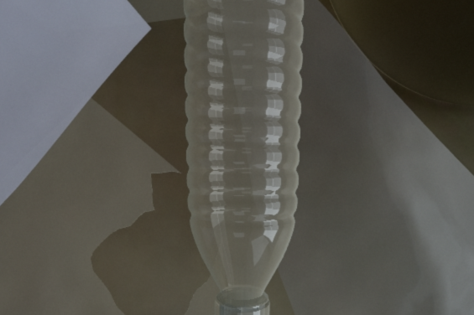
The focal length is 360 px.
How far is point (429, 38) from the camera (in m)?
0.146
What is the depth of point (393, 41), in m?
0.169
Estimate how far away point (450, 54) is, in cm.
14.6
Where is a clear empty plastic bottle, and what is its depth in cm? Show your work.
Location: (231, 158)
Opposite edges: (186, 124), (298, 124)
Span in pixels = 298 − 186 = 112 px
Physical span ≈ 5.3 cm
Distance = focal length × physical span ÷ span in pixels = 360 × 5.3 ÷ 112 = 17.0 cm
